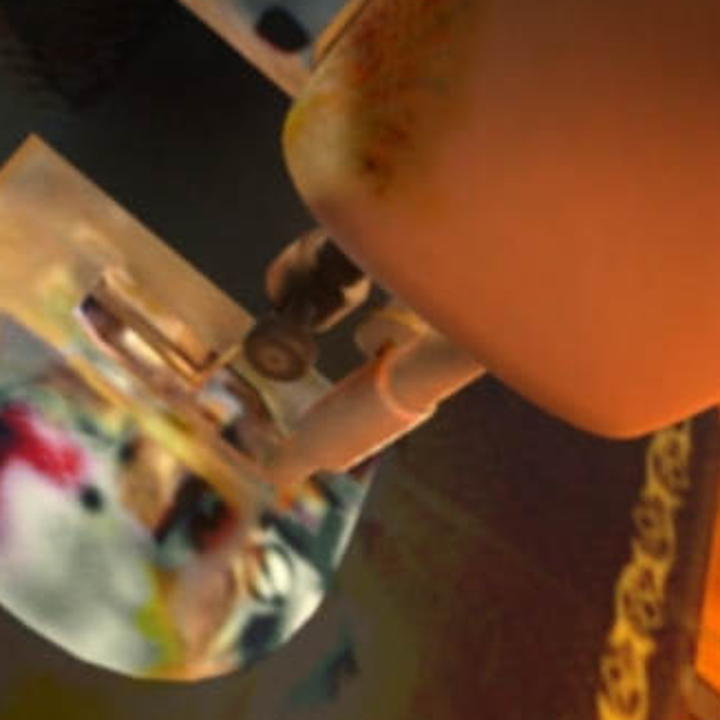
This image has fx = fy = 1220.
How much distance separates the camera from the sewing machine presser bar at (418, 352)? I need it in metres.
Roughly 0.127m from the viewpoint.
What's the distance to the spot at pixel (91, 683) from the camera position? I need it in metres.
Looks like 0.132m.
How far is the sewing machine presser bar at (418, 352) to the sewing machine needle bar at (281, 345)? I need it in metres.
Approximately 0.015m.
Next: depth of the spot at pixel (515, 504) minus depth of the sewing machine needle bar at (281, 345). I need it in metres.
0.063m farther.
Is the spot at pixel (367, 71) in front of the spot at pixel (191, 239), as seen from the camera? Yes or no?
Yes
Need depth of the spot at pixel (91, 716) from the camera. I need it in metres.
0.130m from the camera.
Depth of the spot at pixel (597, 294) from the viewer? I need it in metres.
The camera is 0.087m from the spot at pixel (597, 294).
From this vantage point, how far off is the spot at pixel (374, 89)? I need it in metres.
Somewhere near 0.085m.
